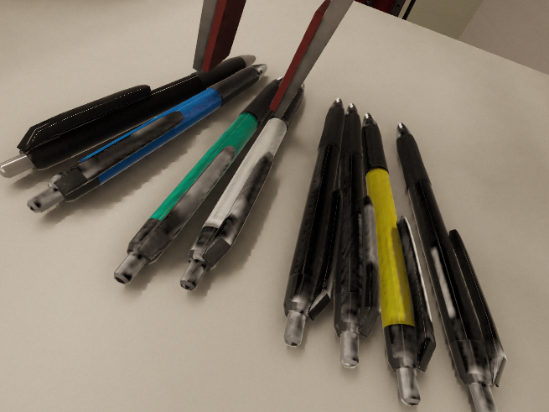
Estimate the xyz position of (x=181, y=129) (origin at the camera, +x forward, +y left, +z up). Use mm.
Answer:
(126, 39, 33)

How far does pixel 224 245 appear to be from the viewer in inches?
3.45

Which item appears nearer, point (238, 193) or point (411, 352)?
point (411, 352)

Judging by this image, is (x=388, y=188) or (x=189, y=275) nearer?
(x=189, y=275)

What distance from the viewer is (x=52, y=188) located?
0.091 metres

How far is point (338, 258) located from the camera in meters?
0.101

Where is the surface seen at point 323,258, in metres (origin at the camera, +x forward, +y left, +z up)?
(0.094, -0.016, -0.017)

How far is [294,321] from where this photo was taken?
3.25 inches

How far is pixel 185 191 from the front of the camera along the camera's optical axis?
9.9 centimetres

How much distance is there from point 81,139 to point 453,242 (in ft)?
0.462

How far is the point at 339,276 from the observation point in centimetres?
9.5

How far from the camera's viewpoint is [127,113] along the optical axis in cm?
11.9

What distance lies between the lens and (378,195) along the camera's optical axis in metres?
0.123

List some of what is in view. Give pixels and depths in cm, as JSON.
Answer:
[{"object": "blue click pen", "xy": [95, 167], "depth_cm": 9.4}, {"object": "white click pen", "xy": [222, 219], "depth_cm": 9.5}, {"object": "black click pen", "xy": [323, 201], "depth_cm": 11.1}, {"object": "yellow click pen", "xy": [400, 284], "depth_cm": 9.5}, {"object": "green click pen", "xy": [155, 230], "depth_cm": 8.4}]

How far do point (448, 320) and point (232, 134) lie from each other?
0.340ft

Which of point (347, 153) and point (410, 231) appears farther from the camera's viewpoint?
point (347, 153)

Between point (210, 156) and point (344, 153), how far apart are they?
0.063m

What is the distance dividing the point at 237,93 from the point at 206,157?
0.060 meters
